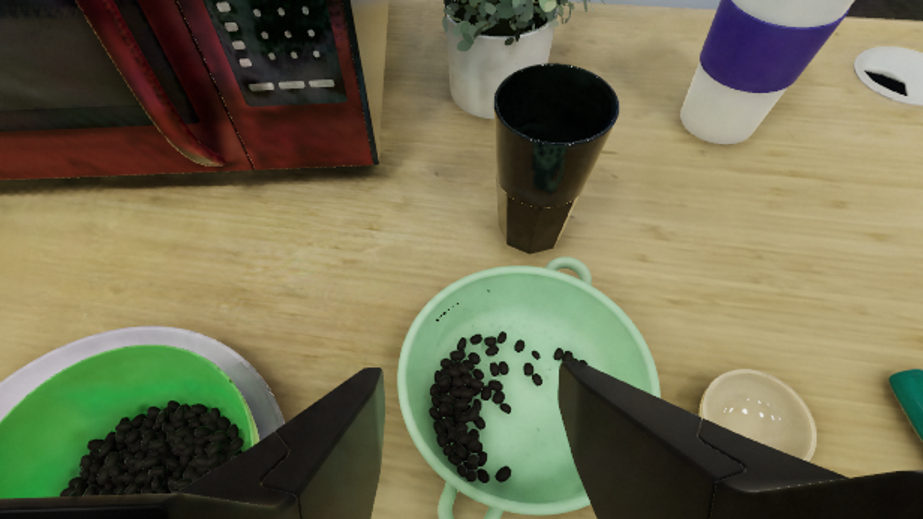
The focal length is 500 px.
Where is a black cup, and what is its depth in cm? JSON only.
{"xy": [541, 113], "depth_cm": 36.2}
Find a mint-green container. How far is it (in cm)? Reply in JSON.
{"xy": [552, 473], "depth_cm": 32.1}
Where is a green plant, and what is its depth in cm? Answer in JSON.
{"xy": [502, 14], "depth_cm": 38.1}
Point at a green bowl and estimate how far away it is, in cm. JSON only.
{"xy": [143, 372], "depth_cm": 32.1}
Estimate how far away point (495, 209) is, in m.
0.439
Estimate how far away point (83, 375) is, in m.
0.305
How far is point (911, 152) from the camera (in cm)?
45.3
